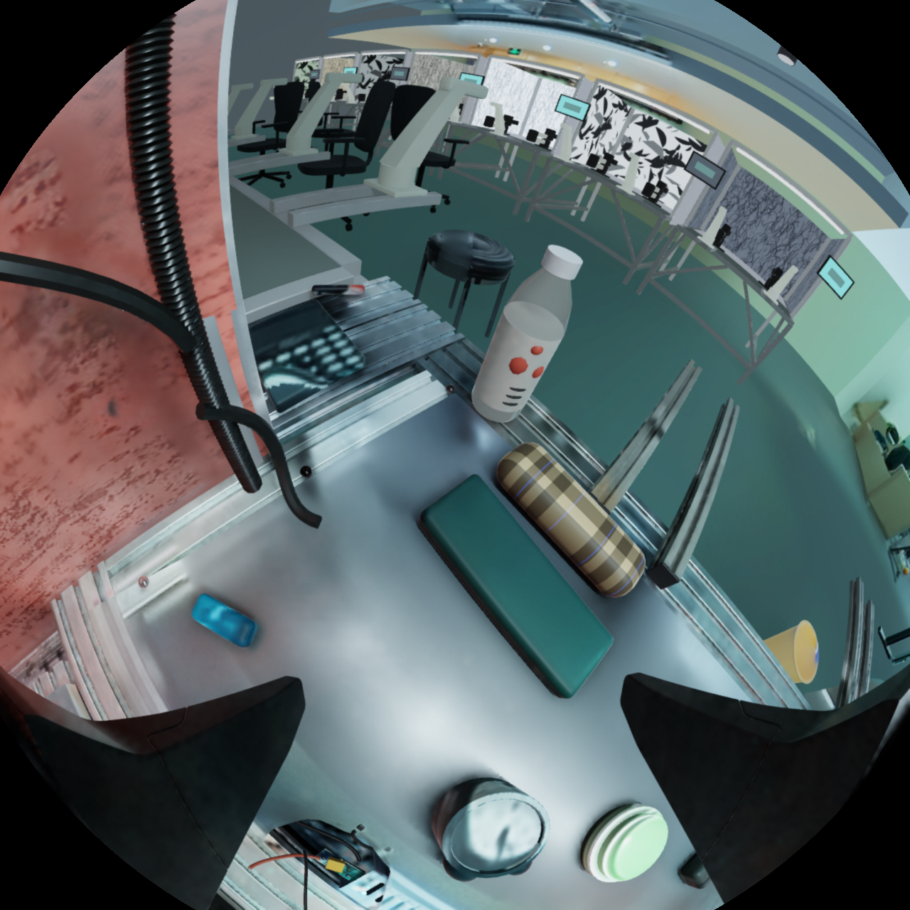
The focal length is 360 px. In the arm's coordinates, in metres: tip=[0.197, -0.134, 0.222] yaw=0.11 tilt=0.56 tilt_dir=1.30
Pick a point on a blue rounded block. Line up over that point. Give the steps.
Blue rounded block: pixel (242, 635)
Going straight down, the gripper lands at: (400, 679)
Error right in the picture ≈ -0.119 m
Error up in the picture ≈ 0.017 m
Picture right, in the arm's axes = (cos(yaw), sin(yaw)) = (cos(0.11), sin(0.11)) = (0.994, 0.110)
Picture up, in the arm's axes = (-sin(yaw), cos(yaw)) = (-0.110, 0.994)
Move = error right * picture right + error up * picture up = -0.119 * (0.994, 0.110) + 0.017 * (-0.110, 0.994) = (-0.120, 0.004) m
New position = tip + move = (0.197, -0.134) + (-0.120, 0.004) = (0.077, -0.130) m
Distance to move = sqrt((-0.120)^2 + 0.004^2) = 0.120 m
Lined up before moving (within 0.02 m)? 0.120 >= 0.02, so no
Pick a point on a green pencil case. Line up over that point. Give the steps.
Green pencil case: pixel (465, 512)
Going straight down, the gripper lands at: (400, 679)
Error right in the picture ≈ 0.045 m
Error up in the picture ≈ 0.136 m
Picture right, in the arm's axes = (cos(yaw), sin(yaw)) = (cos(0.11), sin(0.11)) = (0.994, 0.110)
Picture up, in the arm's axes = (-sin(yaw), cos(yaw)) = (-0.110, 0.994)
Move = error right * picture right + error up * picture up = 0.045 * (0.994, 0.110) + 0.136 * (-0.110, 0.994) = (0.030, 0.140) m
New position = tip + move = (0.197, -0.134) + (0.030, 0.140) = (0.227, 0.006) m
Distance to move = sqrt(0.030^2 + 0.140^2) = 0.143 m
Lined up before moving (within 0.02 m)? 0.143 >= 0.02, so no
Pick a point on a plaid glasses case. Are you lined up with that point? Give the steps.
Plaid glasses case: pixel (564, 510)
Going straight down, the gripper lands at: (400, 679)
Error right in the picture ≈ 0.129 m
Error up in the picture ≈ 0.138 m
Picture right, in the arm's axes = (cos(yaw), sin(yaw)) = (cos(0.11), sin(0.11)) = (0.994, 0.110)
Picture up, in the arm's axes = (-sin(yaw), cos(yaw)) = (-0.110, 0.994)
Move = error right * picture right + error up * picture up = 0.129 * (0.994, 0.110) + 0.138 * (-0.110, 0.994) = (0.113, 0.151) m
New position = tip + move = (0.197, -0.134) + (0.113, 0.151) = (0.310, 0.017) m
Distance to move = sqrt(0.113^2 + 0.151^2) = 0.189 m
Lined up (within 0.02 m)? 0.189 >= 0.02, so no
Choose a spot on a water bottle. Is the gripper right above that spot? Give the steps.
Water bottle: pixel (550, 296)
Going straight down, the gripper lands at: (400, 679)
Error right in the picture ≈ 0.085 m
Error up in the picture ≈ 0.267 m
Picture right, in the arm's axes = (cos(yaw), sin(yaw)) = (cos(0.11), sin(0.11)) = (0.994, 0.110)
Picture up, in the arm's axes = (-sin(yaw), cos(yaw)) = (-0.110, 0.994)
Move = error right * picture right + error up * picture up = 0.085 * (0.994, 0.110) + 0.267 * (-0.110, 0.994) = (0.055, 0.275) m
New position = tip + move = (0.197, -0.134) + (0.055, 0.275) = (0.252, 0.141) m
Distance to move = sqrt(0.055^2 + 0.275^2) = 0.280 m
Lined up (within 0.02 m)? 0.280 >= 0.02, so no
